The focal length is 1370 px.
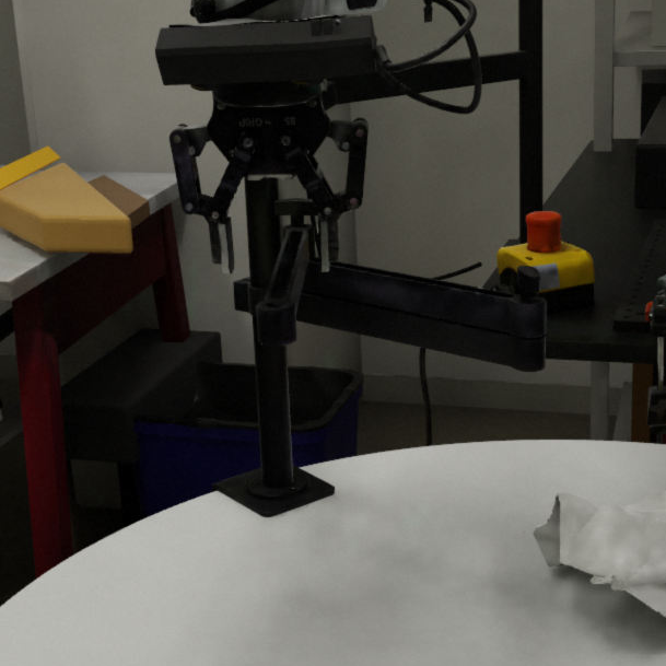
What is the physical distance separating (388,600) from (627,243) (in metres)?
0.814

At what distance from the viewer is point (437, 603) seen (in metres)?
1.014

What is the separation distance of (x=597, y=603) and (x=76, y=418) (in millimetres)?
1418

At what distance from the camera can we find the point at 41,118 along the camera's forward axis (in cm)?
259.5

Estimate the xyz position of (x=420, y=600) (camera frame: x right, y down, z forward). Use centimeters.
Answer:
(6.5, 19.9, 101.8)

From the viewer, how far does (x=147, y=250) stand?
2402 millimetres

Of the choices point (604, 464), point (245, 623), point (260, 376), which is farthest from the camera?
point (604, 464)

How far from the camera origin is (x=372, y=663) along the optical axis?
3.079ft

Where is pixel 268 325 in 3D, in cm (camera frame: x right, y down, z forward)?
(-4.2, -0.5, 89.8)

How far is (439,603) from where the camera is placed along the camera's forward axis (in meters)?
1.014

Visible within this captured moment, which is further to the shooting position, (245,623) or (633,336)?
(633,336)

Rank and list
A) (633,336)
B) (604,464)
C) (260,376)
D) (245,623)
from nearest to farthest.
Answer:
(245,623)
(260,376)
(604,464)
(633,336)

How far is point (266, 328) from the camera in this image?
0.899 metres

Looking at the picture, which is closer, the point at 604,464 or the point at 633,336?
the point at 604,464

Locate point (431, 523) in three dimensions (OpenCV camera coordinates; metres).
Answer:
(0.082, 0.158, 1.142)

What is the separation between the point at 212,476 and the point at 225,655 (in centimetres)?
132.2

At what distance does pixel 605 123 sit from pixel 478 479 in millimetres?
1229

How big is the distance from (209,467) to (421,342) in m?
1.263

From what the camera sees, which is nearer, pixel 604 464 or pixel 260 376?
pixel 260 376

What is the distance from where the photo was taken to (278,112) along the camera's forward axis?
36.44 inches

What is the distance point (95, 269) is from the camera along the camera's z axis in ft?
7.223

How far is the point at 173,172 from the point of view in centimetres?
255.8

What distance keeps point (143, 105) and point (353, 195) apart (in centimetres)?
166.6
